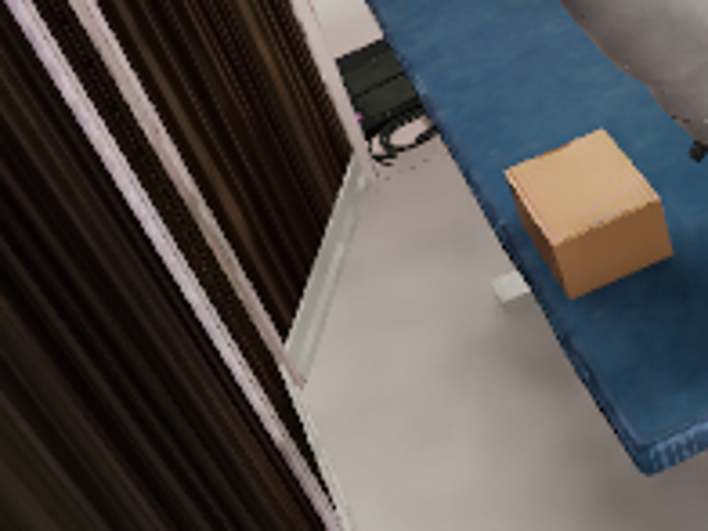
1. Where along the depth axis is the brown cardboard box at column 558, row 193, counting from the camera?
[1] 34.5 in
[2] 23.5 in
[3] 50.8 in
1
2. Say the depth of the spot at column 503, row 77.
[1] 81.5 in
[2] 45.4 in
2
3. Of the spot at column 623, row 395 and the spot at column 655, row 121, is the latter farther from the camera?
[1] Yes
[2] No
1
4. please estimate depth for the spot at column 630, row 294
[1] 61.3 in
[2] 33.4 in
2
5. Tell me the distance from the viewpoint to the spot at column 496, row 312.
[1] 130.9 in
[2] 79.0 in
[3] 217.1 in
2
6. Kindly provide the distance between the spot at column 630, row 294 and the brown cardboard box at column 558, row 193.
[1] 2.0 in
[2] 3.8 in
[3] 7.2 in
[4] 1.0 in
2
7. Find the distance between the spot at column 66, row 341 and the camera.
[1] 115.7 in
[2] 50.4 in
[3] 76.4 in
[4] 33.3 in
4
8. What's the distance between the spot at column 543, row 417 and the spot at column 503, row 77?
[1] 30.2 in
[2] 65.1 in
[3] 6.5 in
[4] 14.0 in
1
